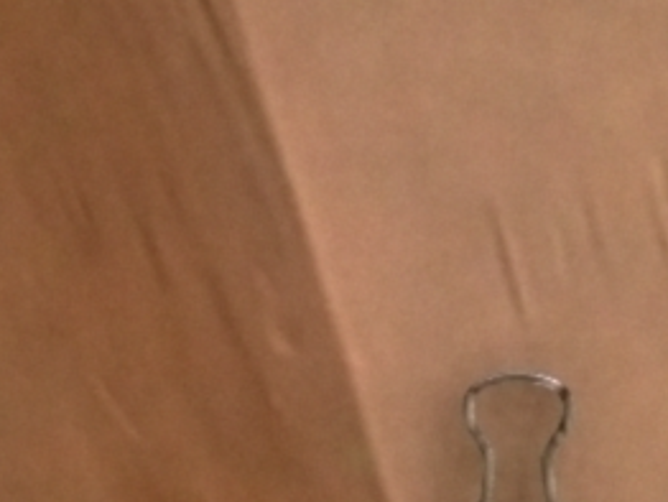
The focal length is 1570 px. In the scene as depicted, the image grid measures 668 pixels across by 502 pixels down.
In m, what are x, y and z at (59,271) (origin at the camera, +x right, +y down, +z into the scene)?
(-0.024, 0.002, 0.137)

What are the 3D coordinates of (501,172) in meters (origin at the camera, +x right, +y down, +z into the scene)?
(0.014, -0.007, 0.136)

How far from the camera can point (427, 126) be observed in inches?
5.34

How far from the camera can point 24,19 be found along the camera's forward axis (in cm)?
13.7

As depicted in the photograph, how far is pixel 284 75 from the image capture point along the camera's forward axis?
136mm

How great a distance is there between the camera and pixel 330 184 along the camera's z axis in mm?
136

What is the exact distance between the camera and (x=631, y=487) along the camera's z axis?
0.14m

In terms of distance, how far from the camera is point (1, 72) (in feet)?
0.45

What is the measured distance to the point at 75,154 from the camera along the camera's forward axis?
136 mm

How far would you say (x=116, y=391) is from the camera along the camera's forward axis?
13.6 cm

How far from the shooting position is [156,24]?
0.447 feet

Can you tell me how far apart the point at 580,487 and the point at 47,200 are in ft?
0.17

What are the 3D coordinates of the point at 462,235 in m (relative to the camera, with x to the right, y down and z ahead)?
(0.011, -0.001, 0.136)
